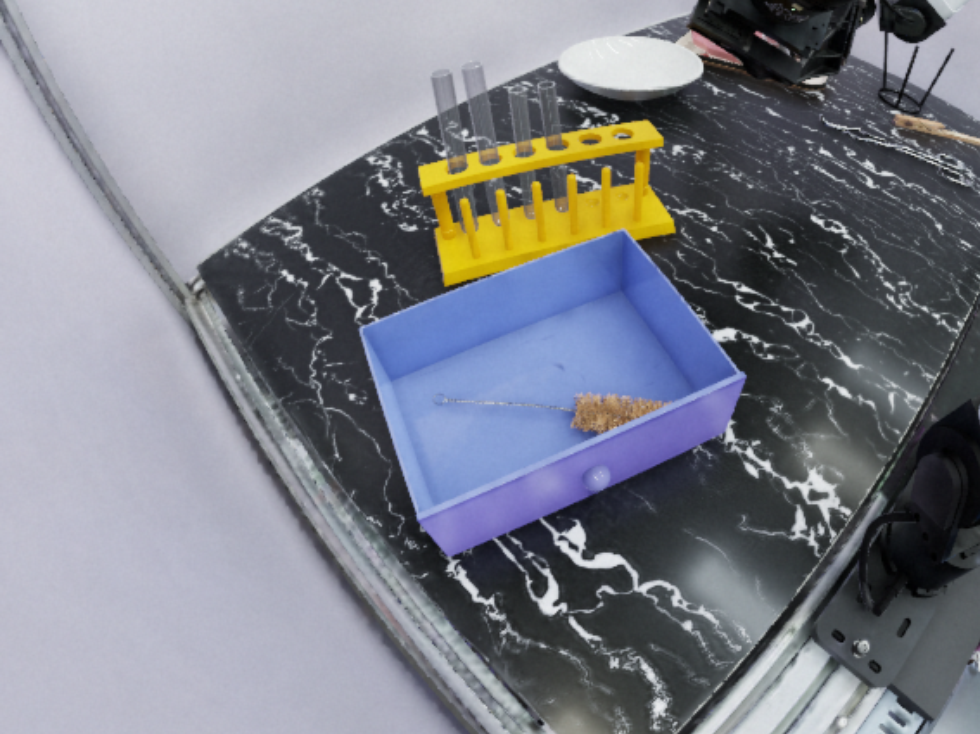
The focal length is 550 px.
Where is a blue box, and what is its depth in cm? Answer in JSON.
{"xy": [522, 356], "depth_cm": 45.9}
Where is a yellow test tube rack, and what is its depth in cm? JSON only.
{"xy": [500, 254], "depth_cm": 50.9}
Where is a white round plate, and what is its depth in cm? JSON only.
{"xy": [623, 61], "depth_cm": 73.6}
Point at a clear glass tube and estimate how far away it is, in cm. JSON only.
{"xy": [448, 121], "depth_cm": 41.6}
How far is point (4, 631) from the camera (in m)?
0.067
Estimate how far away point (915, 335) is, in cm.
44.6
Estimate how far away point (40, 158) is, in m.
0.277
